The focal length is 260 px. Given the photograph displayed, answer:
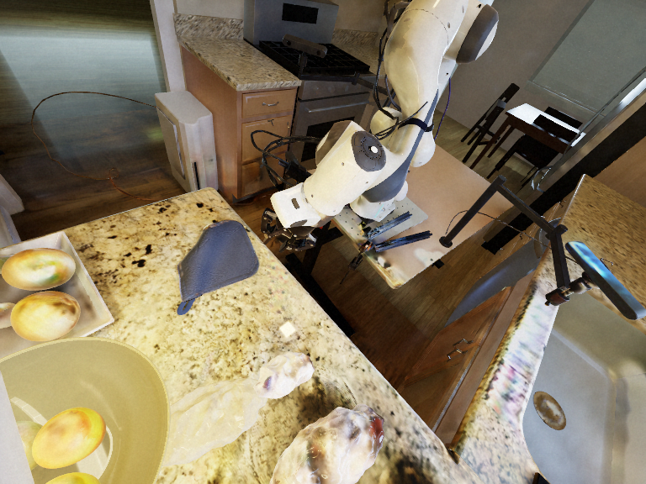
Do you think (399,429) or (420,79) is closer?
(420,79)

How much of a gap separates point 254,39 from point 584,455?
99.91 inches

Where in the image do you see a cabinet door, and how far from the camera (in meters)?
(458, 330), 1.321 meters

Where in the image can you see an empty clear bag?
(231, 415)

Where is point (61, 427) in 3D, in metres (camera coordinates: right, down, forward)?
(-0.333, 0.236, 0.331)

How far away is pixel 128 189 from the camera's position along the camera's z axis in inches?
73.76

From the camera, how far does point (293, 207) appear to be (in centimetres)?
45.5

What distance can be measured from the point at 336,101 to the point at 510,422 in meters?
1.95

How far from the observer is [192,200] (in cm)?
75.5

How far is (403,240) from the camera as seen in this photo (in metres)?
1.08

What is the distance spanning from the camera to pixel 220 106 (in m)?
1.55

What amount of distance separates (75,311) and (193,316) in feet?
0.62

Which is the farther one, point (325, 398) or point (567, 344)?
point (567, 344)

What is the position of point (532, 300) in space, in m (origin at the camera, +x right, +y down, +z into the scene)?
(0.673, 0.188, 0.836)

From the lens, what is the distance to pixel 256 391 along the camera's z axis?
18.17 inches

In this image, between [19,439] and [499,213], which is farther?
[499,213]

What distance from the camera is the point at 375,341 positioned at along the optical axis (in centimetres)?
159.5

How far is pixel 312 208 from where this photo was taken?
0.46m

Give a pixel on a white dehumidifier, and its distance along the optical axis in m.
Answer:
(193, 149), 1.623 m

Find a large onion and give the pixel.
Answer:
(61, 269)

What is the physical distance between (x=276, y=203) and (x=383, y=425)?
1.559ft
